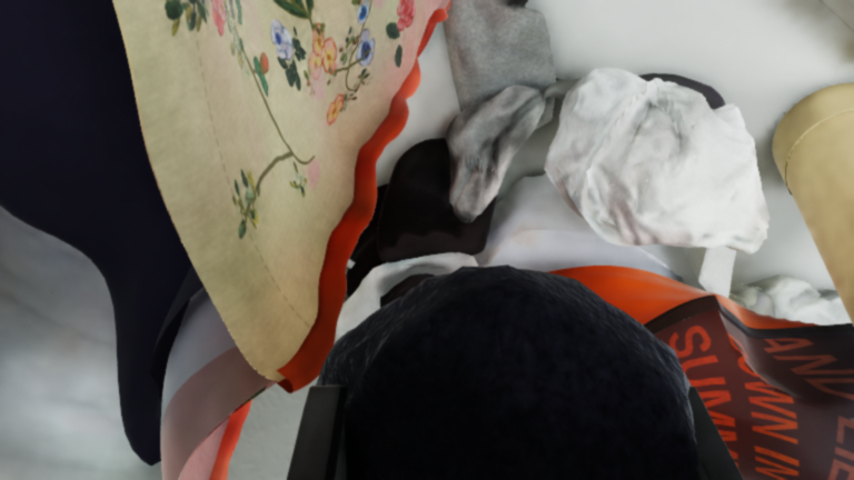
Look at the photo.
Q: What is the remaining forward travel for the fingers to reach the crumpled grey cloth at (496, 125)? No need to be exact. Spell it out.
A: Forty-two centimetres
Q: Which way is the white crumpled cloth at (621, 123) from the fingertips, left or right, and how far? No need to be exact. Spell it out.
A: Right eleven centimetres
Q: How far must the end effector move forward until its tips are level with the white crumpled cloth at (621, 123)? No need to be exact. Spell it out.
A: Thirty-four centimetres
